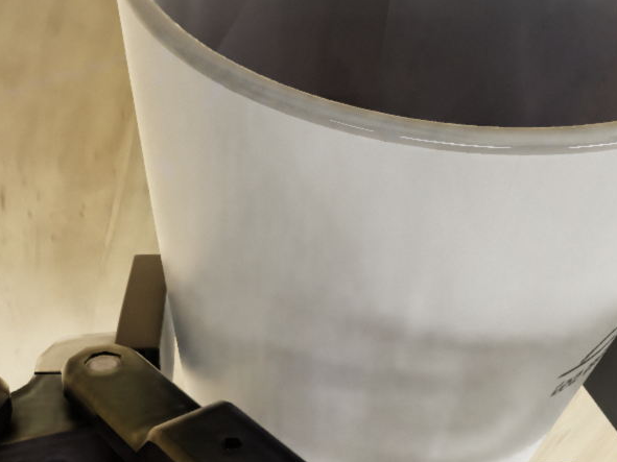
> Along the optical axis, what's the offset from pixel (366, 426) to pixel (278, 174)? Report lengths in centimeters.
Around -3.1 cm.
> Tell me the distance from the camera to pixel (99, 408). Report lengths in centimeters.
Around 10.6 cm.
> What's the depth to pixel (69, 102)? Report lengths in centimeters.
Around 18.2 cm.
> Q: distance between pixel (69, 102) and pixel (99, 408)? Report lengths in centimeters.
Around 9.6 cm.
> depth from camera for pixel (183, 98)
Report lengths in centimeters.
Around 9.0 cm.
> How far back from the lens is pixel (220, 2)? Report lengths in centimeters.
Around 13.5 cm.
